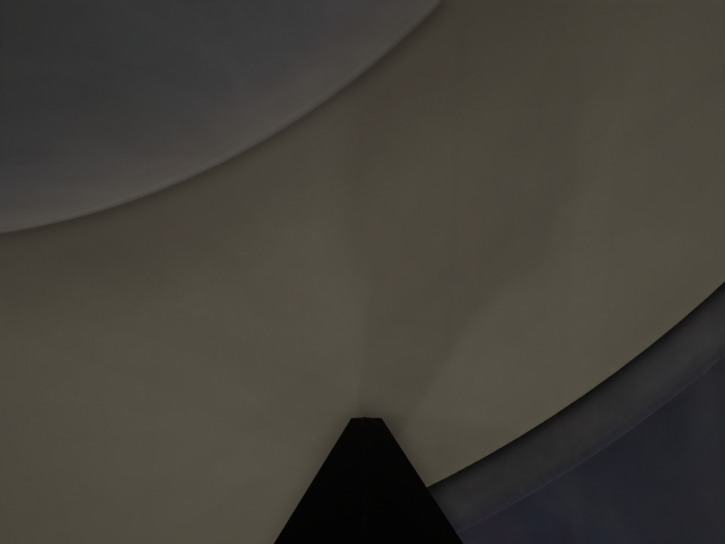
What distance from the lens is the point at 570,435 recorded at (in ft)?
0.26

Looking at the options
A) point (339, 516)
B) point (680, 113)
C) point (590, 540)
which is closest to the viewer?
point (339, 516)

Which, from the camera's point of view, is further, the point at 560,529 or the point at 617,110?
the point at 560,529

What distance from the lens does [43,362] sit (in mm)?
78

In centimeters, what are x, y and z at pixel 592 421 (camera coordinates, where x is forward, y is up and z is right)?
(7.8, -1.8, 2.8)

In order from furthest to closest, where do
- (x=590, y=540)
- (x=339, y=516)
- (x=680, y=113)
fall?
(x=590, y=540) → (x=680, y=113) → (x=339, y=516)

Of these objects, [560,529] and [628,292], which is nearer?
[628,292]

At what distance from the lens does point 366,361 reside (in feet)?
0.25

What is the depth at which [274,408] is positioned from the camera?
7.6 centimetres

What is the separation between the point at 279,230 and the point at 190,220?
0.01m

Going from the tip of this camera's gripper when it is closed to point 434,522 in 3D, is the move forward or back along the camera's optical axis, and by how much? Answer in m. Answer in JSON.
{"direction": "back", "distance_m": 0.028}

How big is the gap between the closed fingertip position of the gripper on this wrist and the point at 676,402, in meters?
0.14

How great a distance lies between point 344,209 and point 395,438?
2.7cm

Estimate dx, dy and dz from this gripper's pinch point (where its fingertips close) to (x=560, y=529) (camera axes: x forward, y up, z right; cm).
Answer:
(11.5, -5.9, 5.9)

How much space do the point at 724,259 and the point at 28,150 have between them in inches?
2.73

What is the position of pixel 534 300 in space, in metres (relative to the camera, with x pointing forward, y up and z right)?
(0.073, -0.003, 0.020)

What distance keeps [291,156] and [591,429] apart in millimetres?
49

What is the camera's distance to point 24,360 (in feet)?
0.26

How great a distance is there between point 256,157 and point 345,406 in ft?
0.10

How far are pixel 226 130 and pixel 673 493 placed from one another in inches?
7.20

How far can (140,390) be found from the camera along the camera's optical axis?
7.7 centimetres

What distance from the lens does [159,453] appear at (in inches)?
3.05

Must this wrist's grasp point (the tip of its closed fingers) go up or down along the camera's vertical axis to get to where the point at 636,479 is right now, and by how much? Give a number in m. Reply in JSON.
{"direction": "down", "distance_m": 0.043}

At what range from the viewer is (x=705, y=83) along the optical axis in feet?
0.23

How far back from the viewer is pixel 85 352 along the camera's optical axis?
7.8 centimetres

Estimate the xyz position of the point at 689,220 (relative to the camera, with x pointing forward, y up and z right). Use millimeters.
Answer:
(72, 6, 36)

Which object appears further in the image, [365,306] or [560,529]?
[560,529]
